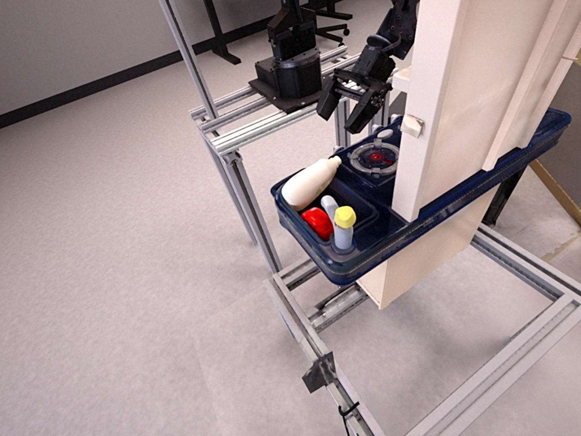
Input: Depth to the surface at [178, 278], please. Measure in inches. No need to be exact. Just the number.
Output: 40
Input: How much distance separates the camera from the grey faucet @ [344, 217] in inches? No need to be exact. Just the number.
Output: 12
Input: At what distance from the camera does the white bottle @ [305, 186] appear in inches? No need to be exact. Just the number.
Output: 15
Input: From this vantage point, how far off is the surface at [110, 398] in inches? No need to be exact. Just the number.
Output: 30
